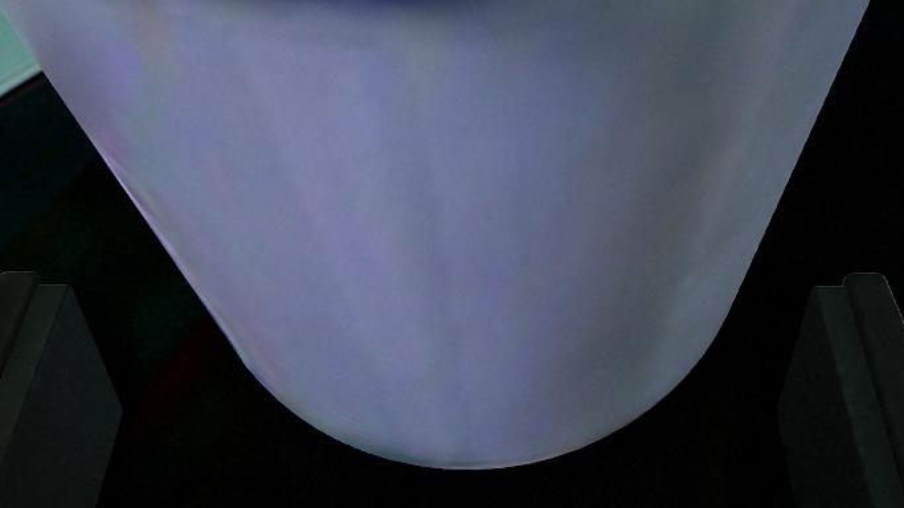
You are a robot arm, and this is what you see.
how far is pixel (805, 275) away from the gripper tips
around 5.0 cm
How far left/right must the TCP travel to sit in line with pixel (802, 159)?
right: 4.6 cm
Can you confirm the jaws are lined up with pixel (56, 159) to within 3 cm? Reply YES or NO.
NO
How far ahead of the fingertips, along the approach axis, is pixel (56, 159)?
around 3.8 cm
What is the projected distance from the fingertips to pixel (802, 159) along the approach direction?
around 3.8 cm
